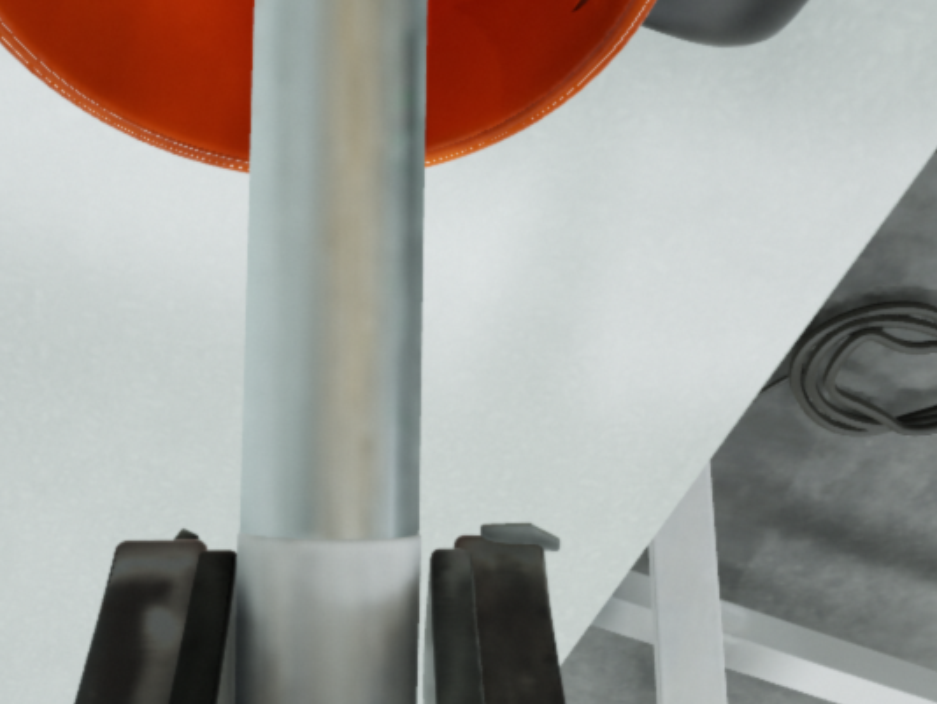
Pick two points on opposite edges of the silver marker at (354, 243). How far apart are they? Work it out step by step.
Physical size ~ 1.0 cm
Edges: (247, 242), (422, 245)
Size in pixels = sqrt((422 - 247)**2 + (245 - 242)**2) = 175 px
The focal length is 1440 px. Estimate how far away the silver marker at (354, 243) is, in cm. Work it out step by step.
Distance = focal length * physical size / size in pixels = 1440 * 1.0 / 175 = 8.2 cm
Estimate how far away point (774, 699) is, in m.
1.79
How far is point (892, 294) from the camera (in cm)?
131.4
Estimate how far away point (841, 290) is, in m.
1.31
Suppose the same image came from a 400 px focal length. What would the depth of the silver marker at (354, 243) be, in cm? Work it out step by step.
Distance = focal length * physical size / size in pixels = 400 * 1.0 / 175 = 2.3 cm
